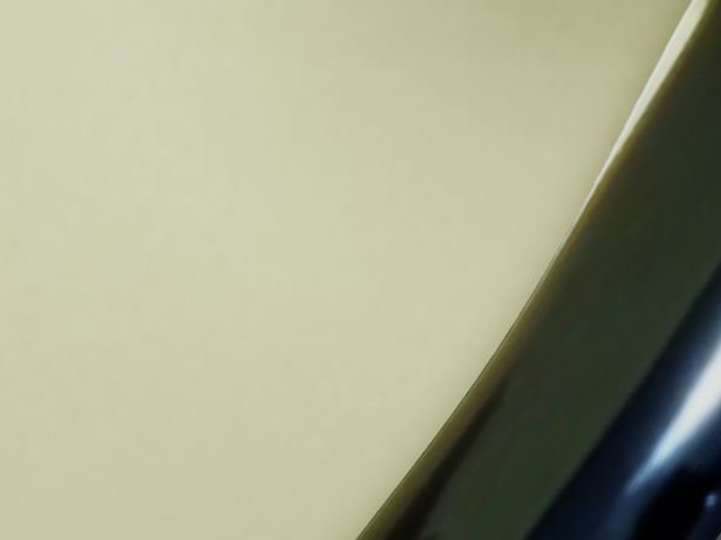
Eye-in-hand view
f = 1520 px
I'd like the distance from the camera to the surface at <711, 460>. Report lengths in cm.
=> 21.8 cm
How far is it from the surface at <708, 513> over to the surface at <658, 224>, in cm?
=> 4.7 cm
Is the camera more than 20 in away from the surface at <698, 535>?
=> nope
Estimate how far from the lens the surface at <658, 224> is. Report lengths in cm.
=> 24.0 cm
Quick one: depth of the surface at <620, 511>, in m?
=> 0.222 m
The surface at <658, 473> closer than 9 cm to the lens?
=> nope
